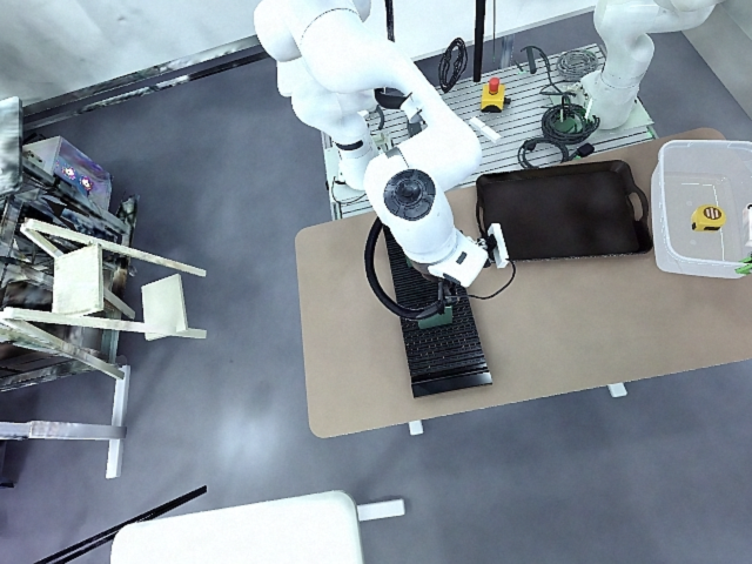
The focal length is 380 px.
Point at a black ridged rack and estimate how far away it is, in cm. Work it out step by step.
Position in the image: (423, 384)
Opposite edges: (406, 354), (479, 340)
Span in pixels = √((479 - 406)² + (354 - 340)²) = 74 px
Real span ≈ 17.6 cm
Depth = focal length · real span / span in pixels = 380 · 17.6 / 74 = 90.4 cm
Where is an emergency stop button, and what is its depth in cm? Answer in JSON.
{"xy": [489, 103], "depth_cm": 131.8}
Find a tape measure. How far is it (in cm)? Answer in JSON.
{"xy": [706, 222], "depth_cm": 88.6}
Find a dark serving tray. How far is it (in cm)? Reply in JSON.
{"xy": [593, 219], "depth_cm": 98.0}
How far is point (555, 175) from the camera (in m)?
1.05
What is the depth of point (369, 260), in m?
0.69
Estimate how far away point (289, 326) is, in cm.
202.7
